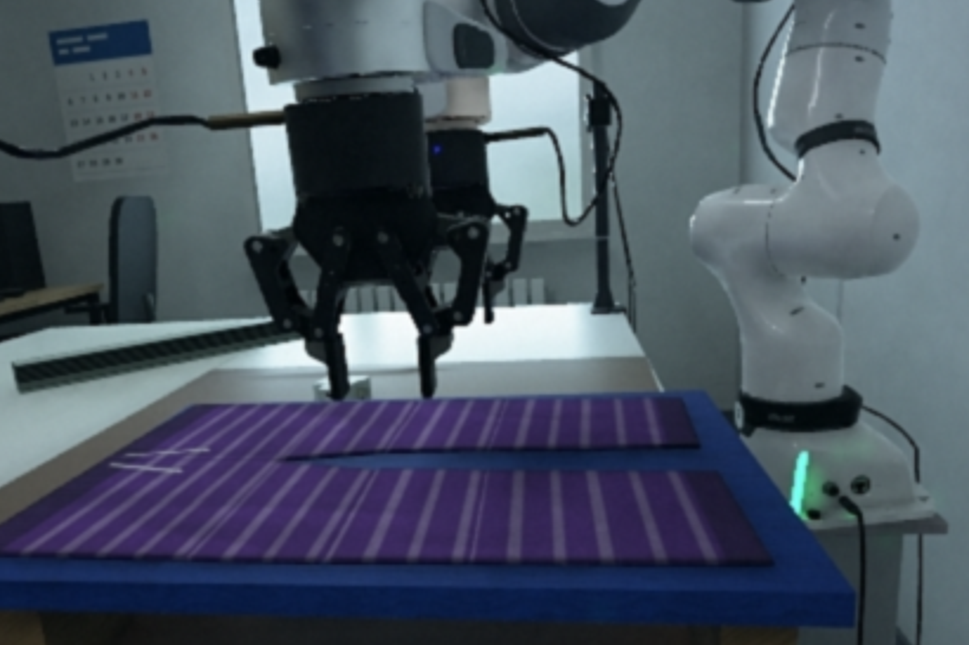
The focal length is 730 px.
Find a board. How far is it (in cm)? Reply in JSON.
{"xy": [745, 620], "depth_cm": 37.6}
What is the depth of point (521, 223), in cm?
64.0
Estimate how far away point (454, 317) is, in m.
0.41
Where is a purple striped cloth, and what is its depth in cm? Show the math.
Position in the image: (166, 511)
Edge pixels: (66, 481), (725, 481)
Span in the image = 725 − 66 = 659 px
True span ≈ 49.4 cm
Distance from the camera = focal length × true span / span in the image = 730 × 49.4 / 659 = 54.7 cm
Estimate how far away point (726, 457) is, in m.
0.55
